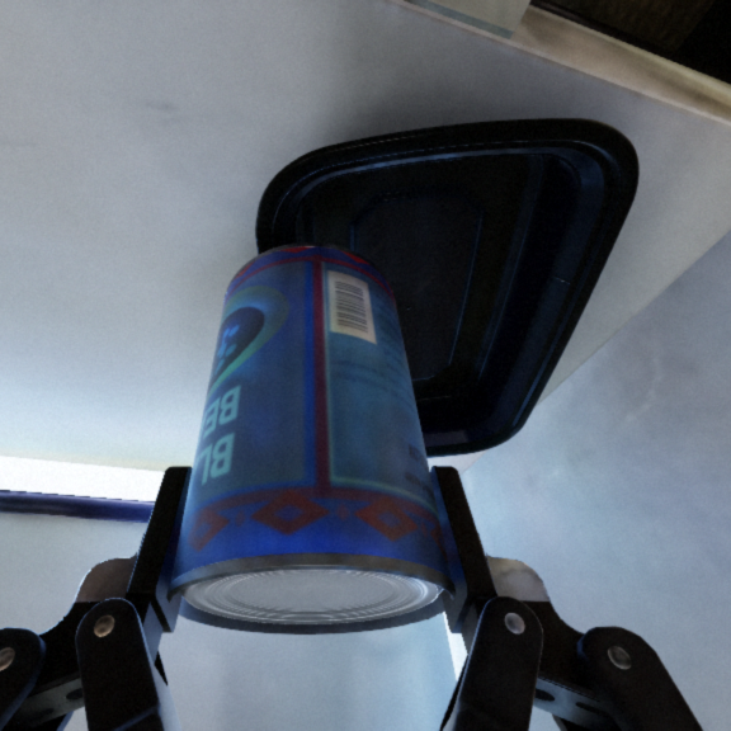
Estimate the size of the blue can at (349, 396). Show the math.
True span ≈ 12.8 cm
Edge pixels: (303, 634), (375, 265)
Span in pixels = √((375 − 303)² + (634 − 265)²) = 376 px
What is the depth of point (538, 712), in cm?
29.6
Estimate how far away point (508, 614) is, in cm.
8.9
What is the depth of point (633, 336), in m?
0.271
